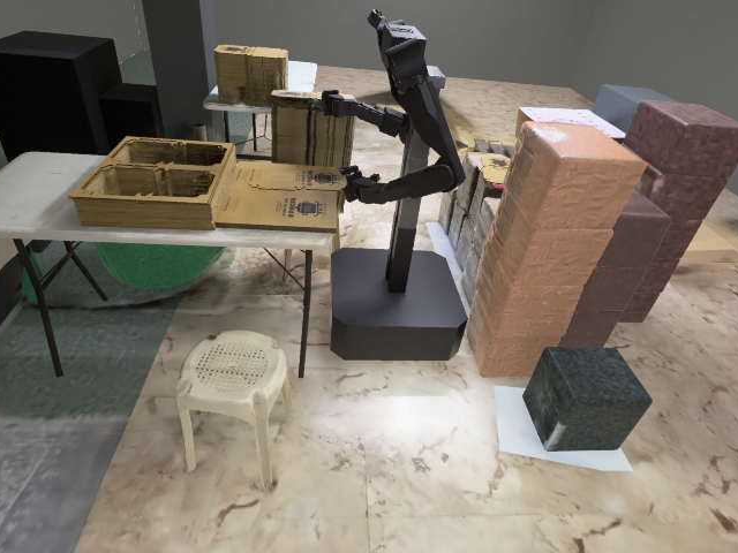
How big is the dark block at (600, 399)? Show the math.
True span ≈ 48.2 cm
Edges: (523, 399), (652, 399)
Apparent span = 652 − 523 = 129 px
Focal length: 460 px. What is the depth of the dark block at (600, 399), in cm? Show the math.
Depth = focal length × true span ÷ apparent span = 460 × 48.2 ÷ 129 = 171.9 cm
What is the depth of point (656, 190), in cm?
203.2
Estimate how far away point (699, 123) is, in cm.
187.9
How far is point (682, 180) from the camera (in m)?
2.006
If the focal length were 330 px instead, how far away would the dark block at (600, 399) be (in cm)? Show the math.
Depth = focal length × true span ÷ apparent span = 330 × 48.2 ÷ 129 = 123.3 cm
